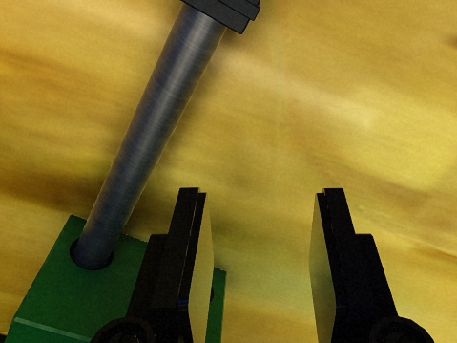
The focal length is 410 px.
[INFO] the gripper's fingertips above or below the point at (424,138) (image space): below
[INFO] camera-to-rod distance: 4.7 inches
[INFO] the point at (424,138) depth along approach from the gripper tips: 2.0 inches
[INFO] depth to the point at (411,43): 5.5 inches
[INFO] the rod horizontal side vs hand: left
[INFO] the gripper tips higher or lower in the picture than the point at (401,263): higher
